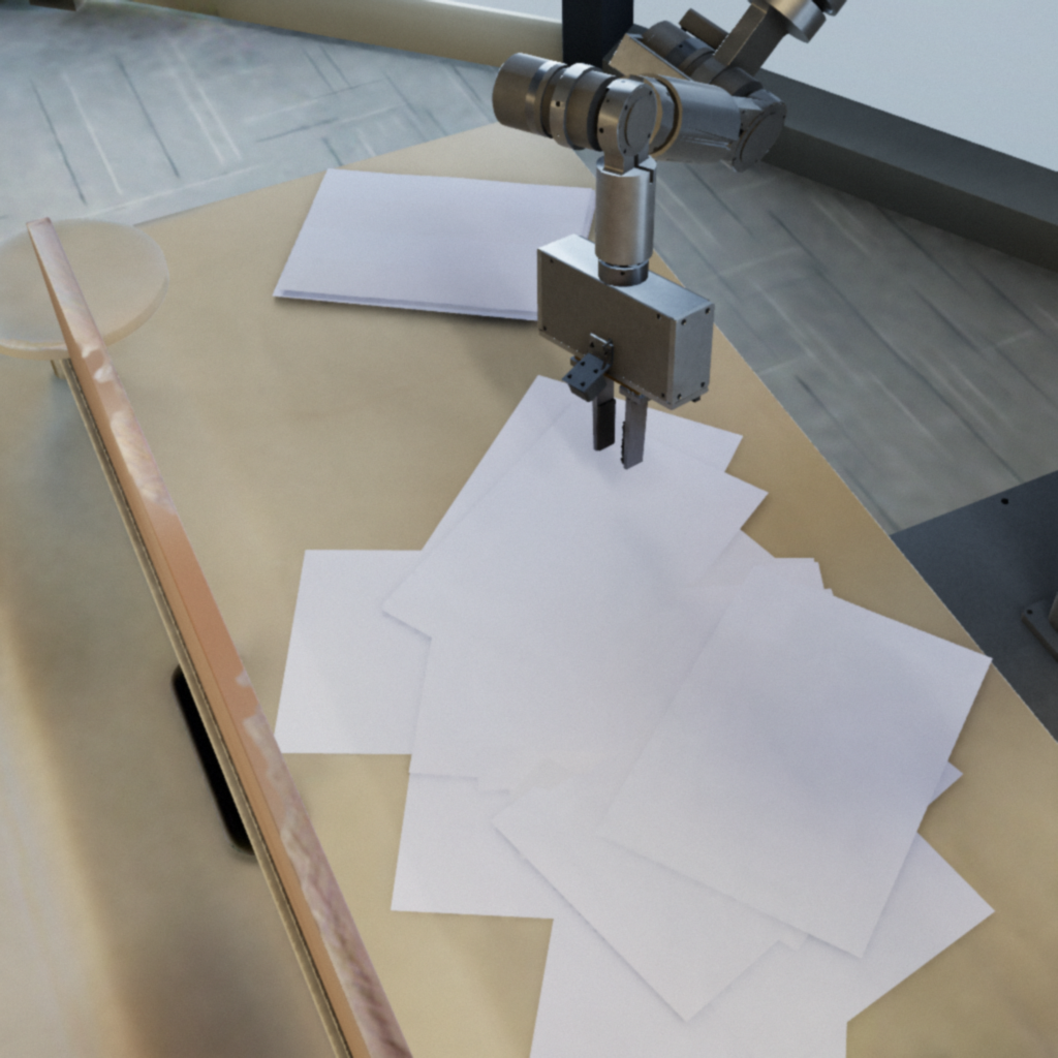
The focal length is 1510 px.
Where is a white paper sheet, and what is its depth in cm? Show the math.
Location: (857, 726)
Edges: (678, 691), (926, 808)
Size in pixels = √((926 - 678)² + (808 - 691)²) = 274 px
Actual size ≈ 20.9 cm
Depth = focal length × actual size / size in pixels = 1510 × 20.9 / 274 = 115.2 cm
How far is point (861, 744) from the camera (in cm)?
117.1
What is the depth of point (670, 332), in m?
1.179
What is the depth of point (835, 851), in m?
1.111
